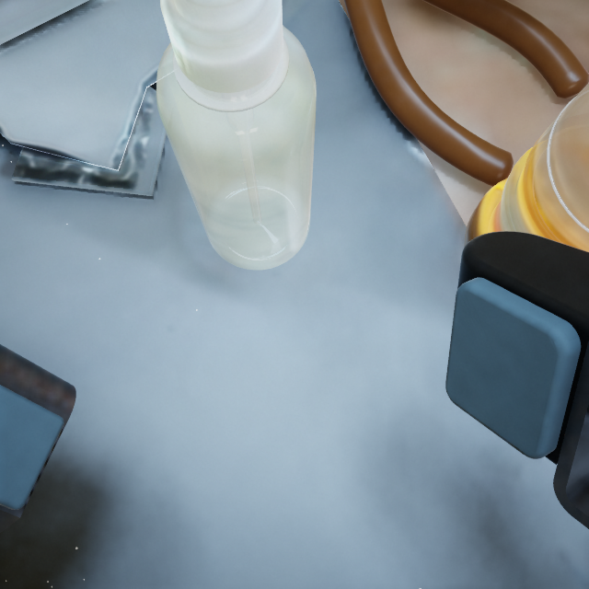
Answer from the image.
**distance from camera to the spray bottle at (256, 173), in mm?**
The depth is 135 millimetres.

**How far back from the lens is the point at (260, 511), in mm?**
185 millimetres, roughly.

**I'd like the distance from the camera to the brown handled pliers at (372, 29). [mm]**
214 millimetres, roughly.

